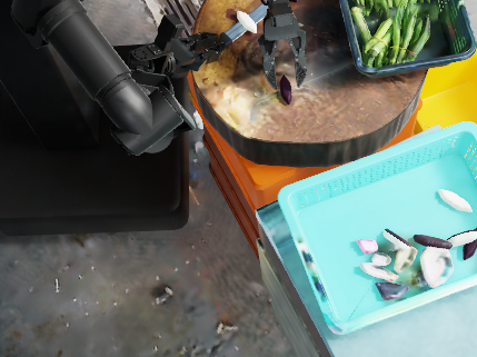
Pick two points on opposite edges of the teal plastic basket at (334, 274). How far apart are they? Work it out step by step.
Real size: about 30.9 cm
Edges: (383, 150), (438, 298)
Apparent size = sqrt((438 - 383)^2 + (298 - 150)^2) = 158 px
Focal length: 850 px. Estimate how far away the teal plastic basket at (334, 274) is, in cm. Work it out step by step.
Distance from the camera = focal length * real size / apparent size = 850 * 30.9 / 158 = 166.2 cm
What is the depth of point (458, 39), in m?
1.882
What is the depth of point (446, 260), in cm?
164.8
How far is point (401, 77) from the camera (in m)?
1.917
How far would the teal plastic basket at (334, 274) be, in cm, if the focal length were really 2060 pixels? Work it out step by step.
Distance from the camera = focal length * real size / apparent size = 2060 * 30.9 / 158 = 402.9 cm
